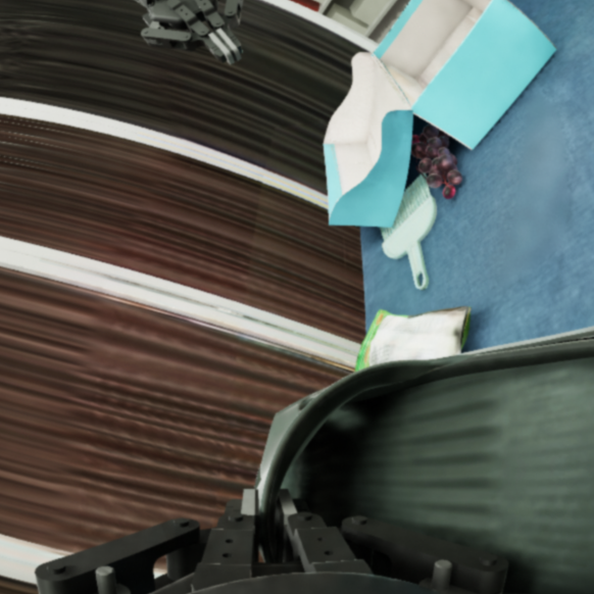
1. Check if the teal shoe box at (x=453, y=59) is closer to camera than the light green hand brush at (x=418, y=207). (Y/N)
Y
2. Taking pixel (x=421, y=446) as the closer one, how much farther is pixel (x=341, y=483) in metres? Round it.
Compared with pixel (x=421, y=446), pixel (x=341, y=483) is farther from the lens by 0.05 m.
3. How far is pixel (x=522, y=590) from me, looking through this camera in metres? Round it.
By my estimate, pixel (x=522, y=590) is 0.09 m from the camera.
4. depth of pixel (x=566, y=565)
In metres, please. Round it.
Pixel (x=566, y=565) is at a depth of 0.08 m.
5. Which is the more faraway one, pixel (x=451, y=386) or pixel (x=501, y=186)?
Measured from the camera, the farther of pixel (x=451, y=386) and pixel (x=501, y=186) is pixel (x=501, y=186).
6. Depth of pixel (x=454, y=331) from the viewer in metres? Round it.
The depth of pixel (x=454, y=331) is 0.39 m.
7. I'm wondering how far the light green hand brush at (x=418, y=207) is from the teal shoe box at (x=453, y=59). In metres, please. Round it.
The straight-line distance between the teal shoe box at (x=453, y=59) and the light green hand brush at (x=418, y=207) is 0.22 m.
